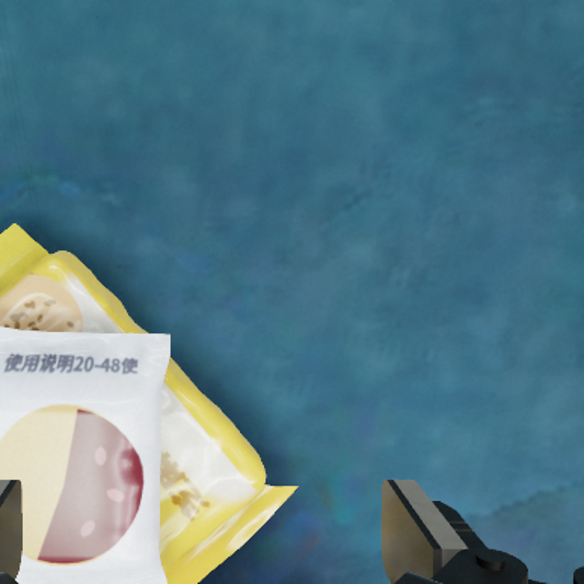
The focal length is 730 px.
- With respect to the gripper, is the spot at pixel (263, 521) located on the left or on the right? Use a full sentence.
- In this image, the spot at pixel (263, 521) sits on the gripper's right.
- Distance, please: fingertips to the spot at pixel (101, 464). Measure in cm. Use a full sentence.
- Distance from the claw tips to the spot at pixel (101, 464) is estimated at 6.9 centimetres.
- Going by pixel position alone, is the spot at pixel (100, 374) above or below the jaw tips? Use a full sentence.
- The spot at pixel (100, 374) appears above the jaw tips in the image.
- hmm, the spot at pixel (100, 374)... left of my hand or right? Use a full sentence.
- The lateral correction needed for the spot at pixel (100, 374) is to the left.
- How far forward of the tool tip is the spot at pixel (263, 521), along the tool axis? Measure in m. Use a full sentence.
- For the fingertips to be even with the spot at pixel (263, 521), the arm must advance 0.104 metres.
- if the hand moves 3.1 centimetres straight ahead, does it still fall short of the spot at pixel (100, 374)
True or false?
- true
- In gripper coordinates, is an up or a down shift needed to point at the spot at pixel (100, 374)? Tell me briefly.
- It's up in the gripper's frame.
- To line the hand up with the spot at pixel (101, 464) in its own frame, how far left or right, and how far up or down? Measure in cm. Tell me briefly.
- You'd move 3.2 centimetres to the left and 1.1 centimetres down.
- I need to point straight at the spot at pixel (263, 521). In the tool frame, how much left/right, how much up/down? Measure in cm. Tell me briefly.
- It's 2.5 centimetres to the right and 5.0 centimetres down.
